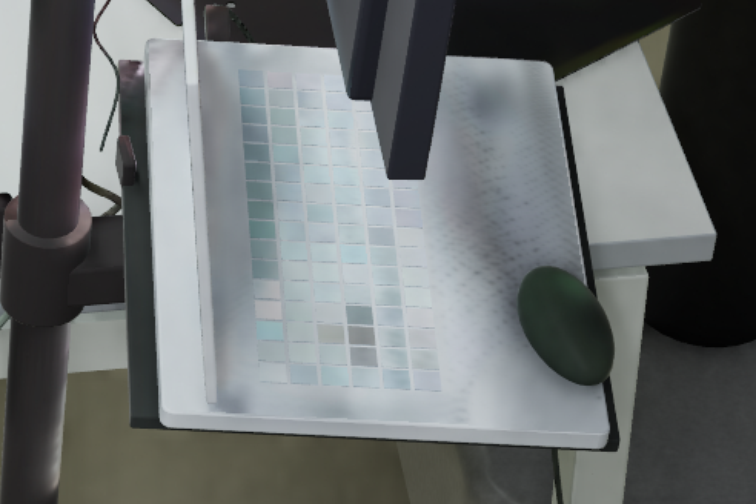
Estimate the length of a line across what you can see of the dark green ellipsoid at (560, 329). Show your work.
True size ≈ 4.9 cm
Opposite edges: (531, 347), (600, 305)
Apparent size = sqrt((600 - 531)^2 + (347 - 305)^2) = 81 px
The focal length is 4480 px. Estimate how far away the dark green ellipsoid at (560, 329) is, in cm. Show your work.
Distance from the camera = focal length * true size / apparent size = 4480 * 4.9 / 81 = 271.0 cm
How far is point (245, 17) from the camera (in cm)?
312.3
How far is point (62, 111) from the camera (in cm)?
266.0
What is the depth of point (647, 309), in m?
3.590
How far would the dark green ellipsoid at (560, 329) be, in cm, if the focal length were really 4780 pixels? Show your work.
Distance from the camera = focal length * true size / apparent size = 4780 * 4.9 / 81 = 289.2 cm
